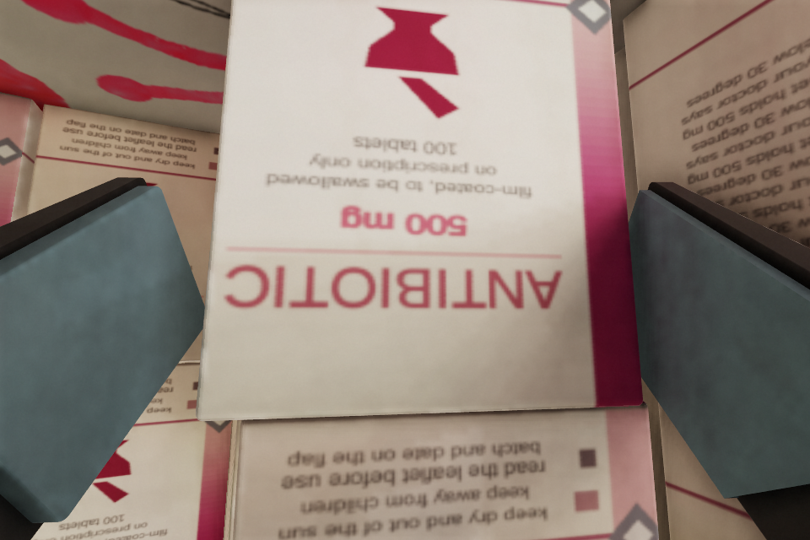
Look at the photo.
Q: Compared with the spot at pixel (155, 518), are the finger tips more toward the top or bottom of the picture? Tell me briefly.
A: The finger tips are closer to the top edge than the spot at pixel (155, 518).
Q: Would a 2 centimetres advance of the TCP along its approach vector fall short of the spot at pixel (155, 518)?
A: No.
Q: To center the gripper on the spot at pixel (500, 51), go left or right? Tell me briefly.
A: Horizontally, the spot at pixel (500, 51) is offset from the gripper to the right.
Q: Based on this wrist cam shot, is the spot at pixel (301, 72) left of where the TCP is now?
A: Yes.
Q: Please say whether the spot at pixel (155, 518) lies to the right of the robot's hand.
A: No.
